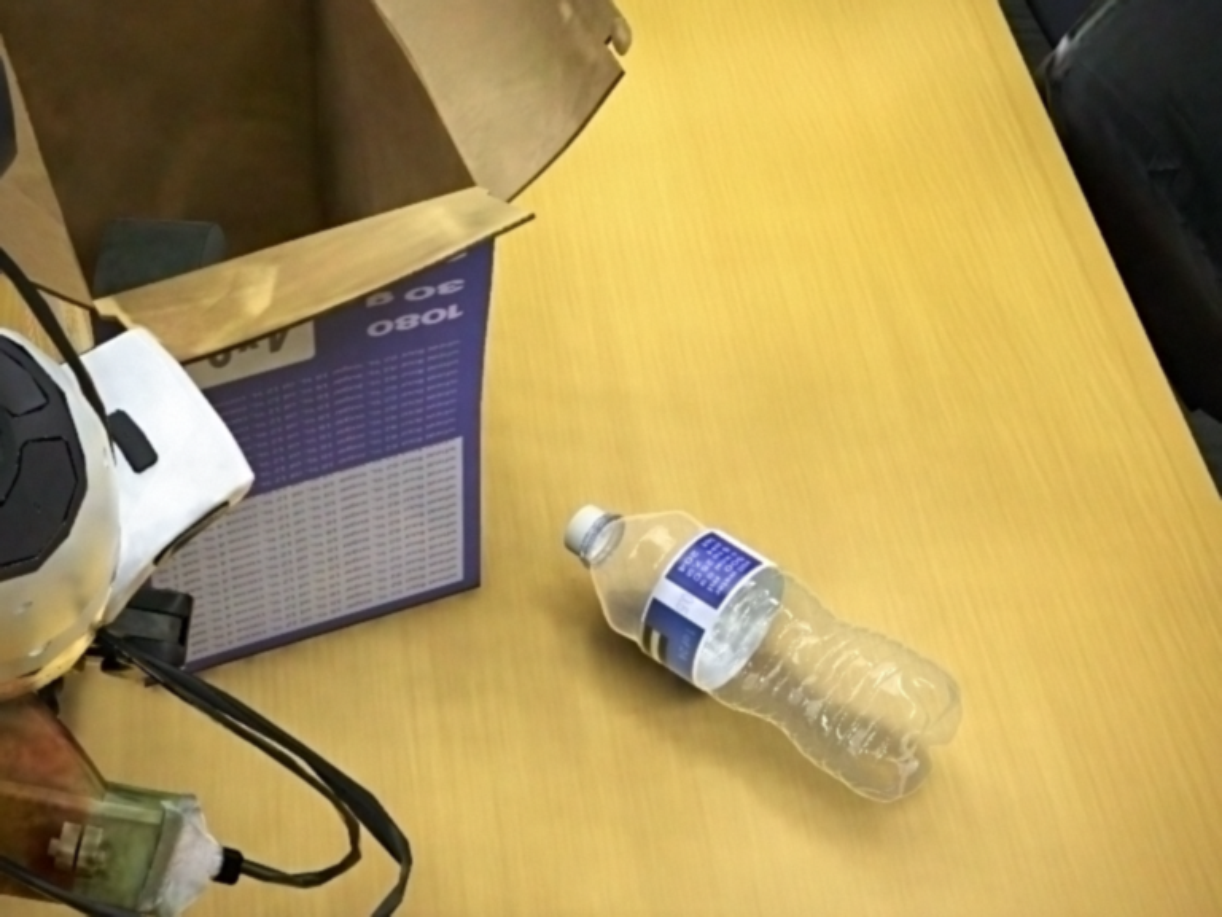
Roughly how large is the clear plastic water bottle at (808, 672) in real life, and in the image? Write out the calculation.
Actual size ≈ 18.8 cm
Endpoints: (585, 534), (930, 748)
Size in the image = √((930 − 585)² + (748 − 534)²) = 406 px
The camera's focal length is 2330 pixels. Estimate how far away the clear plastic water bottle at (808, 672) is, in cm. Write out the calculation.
Distance = focal length × actual size / size in the image = 2330 × 18.8 / 406 = 107.9 cm
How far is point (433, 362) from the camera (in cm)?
100.3
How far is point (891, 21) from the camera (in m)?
1.471
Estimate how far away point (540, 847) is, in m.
1.012
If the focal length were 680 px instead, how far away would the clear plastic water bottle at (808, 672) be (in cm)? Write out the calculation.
Distance = focal length × actual size / size in the image = 680 × 18.8 / 406 = 31.5 cm
